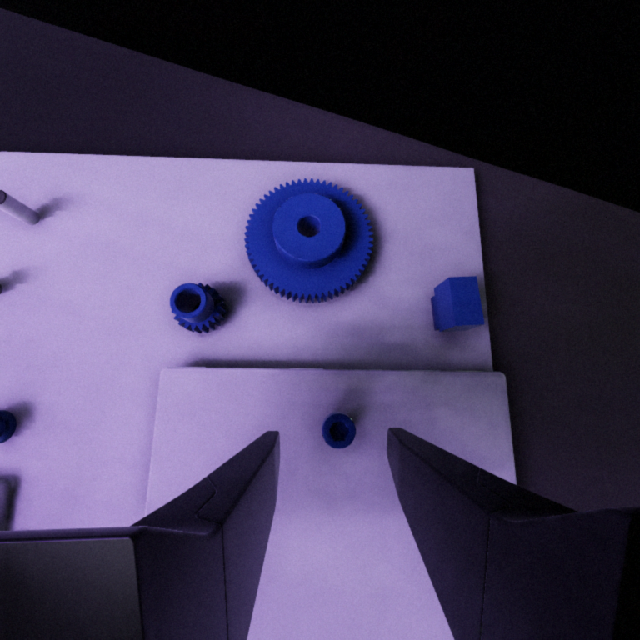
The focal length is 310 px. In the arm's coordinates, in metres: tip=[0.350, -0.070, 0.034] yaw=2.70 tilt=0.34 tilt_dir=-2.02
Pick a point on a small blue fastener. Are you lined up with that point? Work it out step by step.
Small blue fastener: pixel (342, 431)
Going straight down, the gripper lands at: (331, 438)
Offset right in the image ≈ 0.005 m
Offset up in the image ≈ 0.001 m
Image right, in the arm's axes = (cos(yaw), sin(yaw)) = (cos(2.70), sin(2.70)) = (-0.904, 0.427)
Image up, in the arm's axes = (-sin(yaw), cos(yaw)) = (-0.427, -0.904)
Move = offset right * image right + offset up * image up = 0.005 * (-0.904, 0.427) + 0.001 * (-0.427, -0.904) = (-0.005, 0.001) m
Target = tip + move = (0.350, -0.070) + (-0.005, 0.001) = (0.345, -0.069) m
Distance to move = sqrt((-0.005)^2 + 0.001^2) = 0.005 m
Lined up (within 0.02 m)? 0.005 < 0.02, so yes
